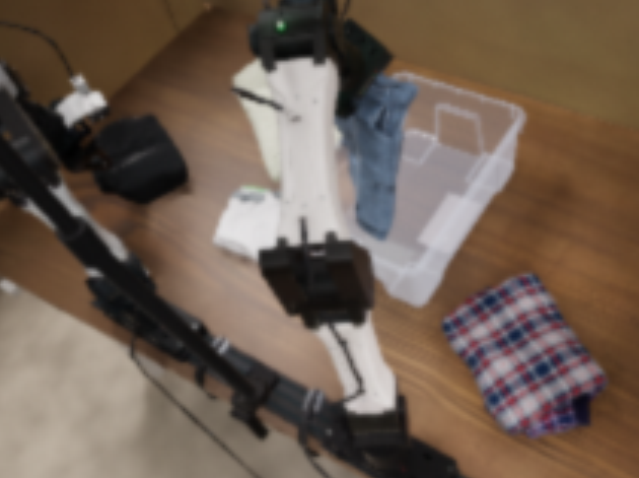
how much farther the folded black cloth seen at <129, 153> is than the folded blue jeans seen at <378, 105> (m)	0.62
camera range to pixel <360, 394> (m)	0.83
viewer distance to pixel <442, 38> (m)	1.41
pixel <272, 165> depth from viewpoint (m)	1.41
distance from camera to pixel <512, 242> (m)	1.19
